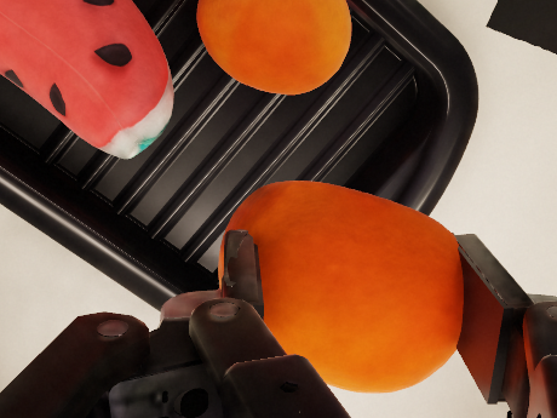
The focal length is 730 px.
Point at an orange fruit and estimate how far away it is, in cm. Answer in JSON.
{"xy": [288, 52], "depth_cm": 23.8}
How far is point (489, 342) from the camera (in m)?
0.140
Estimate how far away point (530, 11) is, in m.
0.294
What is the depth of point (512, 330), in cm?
13.5
